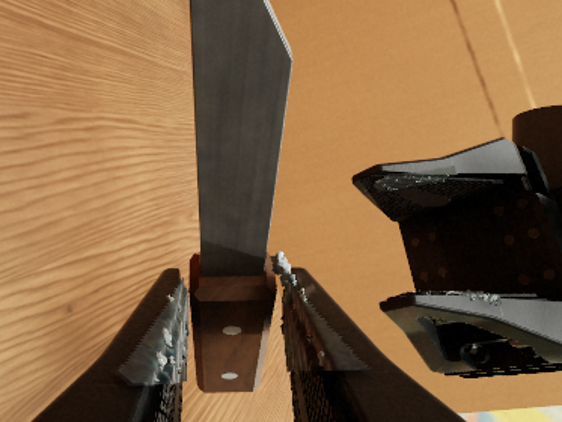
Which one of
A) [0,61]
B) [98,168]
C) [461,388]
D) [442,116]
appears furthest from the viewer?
[461,388]

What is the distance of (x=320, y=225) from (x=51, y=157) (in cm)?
52.7

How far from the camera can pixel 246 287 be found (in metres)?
0.09

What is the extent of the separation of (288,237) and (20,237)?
0.56m

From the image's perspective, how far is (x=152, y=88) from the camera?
0.57 metres

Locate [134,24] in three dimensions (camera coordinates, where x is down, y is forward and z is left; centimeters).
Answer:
(-23.7, 56.3, 18.6)

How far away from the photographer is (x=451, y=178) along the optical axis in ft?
0.71

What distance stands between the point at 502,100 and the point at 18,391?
713 mm

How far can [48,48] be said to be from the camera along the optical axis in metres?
0.39

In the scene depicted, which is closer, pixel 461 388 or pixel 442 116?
pixel 442 116

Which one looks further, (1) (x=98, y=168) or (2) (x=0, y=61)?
(1) (x=98, y=168)

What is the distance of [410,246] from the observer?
27.1 centimetres

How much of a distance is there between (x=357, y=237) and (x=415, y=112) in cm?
21.6

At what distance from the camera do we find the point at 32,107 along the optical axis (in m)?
0.35

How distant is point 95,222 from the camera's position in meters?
0.40

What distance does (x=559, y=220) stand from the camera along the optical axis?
23.8 centimetres

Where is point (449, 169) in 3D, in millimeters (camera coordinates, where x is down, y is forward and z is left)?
(-19, 214, -68)

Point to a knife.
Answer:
(238, 32)
